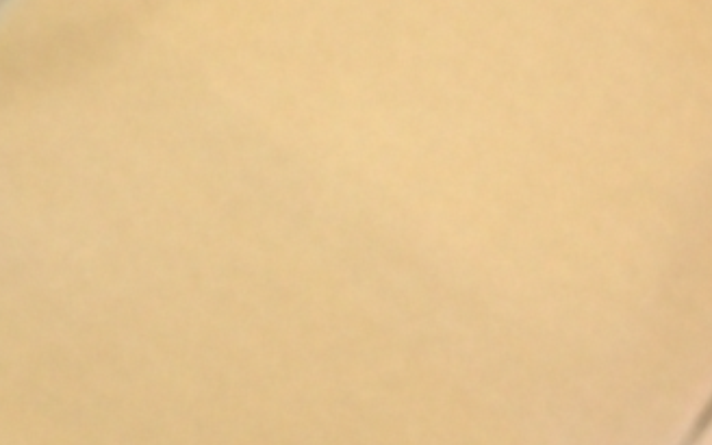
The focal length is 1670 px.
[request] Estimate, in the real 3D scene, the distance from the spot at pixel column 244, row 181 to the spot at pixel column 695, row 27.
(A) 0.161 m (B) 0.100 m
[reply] (B)
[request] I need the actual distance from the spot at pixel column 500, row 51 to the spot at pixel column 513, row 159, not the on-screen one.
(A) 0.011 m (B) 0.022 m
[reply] (B)
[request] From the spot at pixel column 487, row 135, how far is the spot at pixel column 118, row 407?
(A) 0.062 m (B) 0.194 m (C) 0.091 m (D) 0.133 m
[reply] (C)
